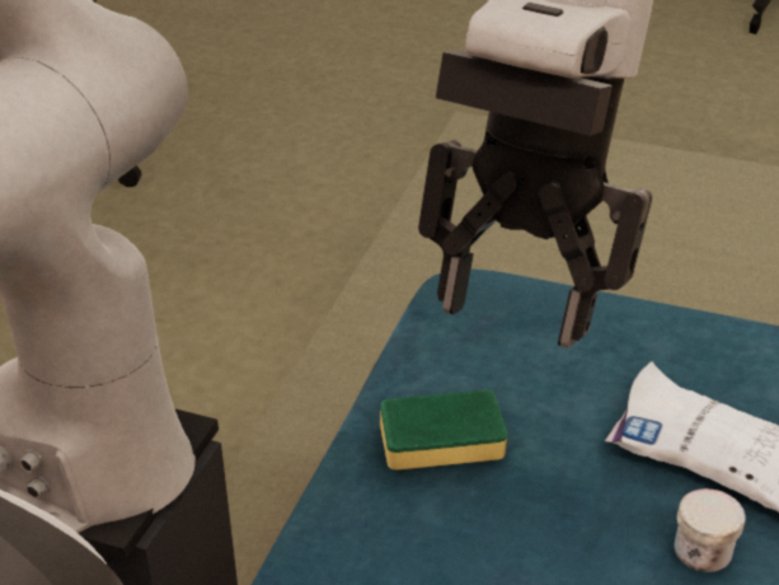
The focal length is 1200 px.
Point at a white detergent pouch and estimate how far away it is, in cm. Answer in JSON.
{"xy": [709, 452], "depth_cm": 108.2}
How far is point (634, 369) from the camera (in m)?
1.218
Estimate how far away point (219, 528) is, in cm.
115.5
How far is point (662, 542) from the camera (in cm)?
103.6
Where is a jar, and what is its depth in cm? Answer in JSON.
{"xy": [714, 556], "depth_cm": 99.7}
